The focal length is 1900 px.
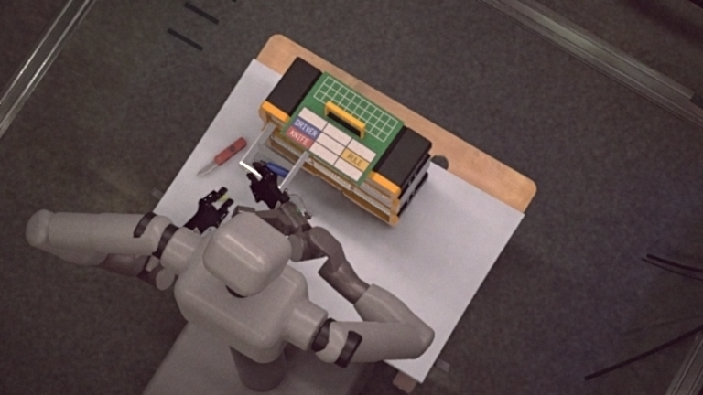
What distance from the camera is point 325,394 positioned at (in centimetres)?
503.3

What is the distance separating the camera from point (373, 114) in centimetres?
451.2

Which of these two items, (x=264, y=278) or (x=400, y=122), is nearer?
(x=264, y=278)

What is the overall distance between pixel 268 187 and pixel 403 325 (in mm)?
469

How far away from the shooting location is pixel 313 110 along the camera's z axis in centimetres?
451.5

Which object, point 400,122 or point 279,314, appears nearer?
point 279,314

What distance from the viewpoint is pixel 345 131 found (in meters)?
4.501

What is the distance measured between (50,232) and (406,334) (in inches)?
32.90

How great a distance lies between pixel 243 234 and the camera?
3925 mm

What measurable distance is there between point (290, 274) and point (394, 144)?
1.767 feet

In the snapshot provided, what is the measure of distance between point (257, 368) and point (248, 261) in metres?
0.869

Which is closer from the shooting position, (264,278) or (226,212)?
(264,278)

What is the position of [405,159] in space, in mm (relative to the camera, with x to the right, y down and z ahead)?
(129, -90, 4488)

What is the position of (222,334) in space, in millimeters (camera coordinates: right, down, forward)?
(-281, 299, 4160)

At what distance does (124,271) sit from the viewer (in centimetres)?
448.4

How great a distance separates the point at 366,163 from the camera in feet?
14.695

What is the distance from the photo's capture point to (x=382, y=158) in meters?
4.500
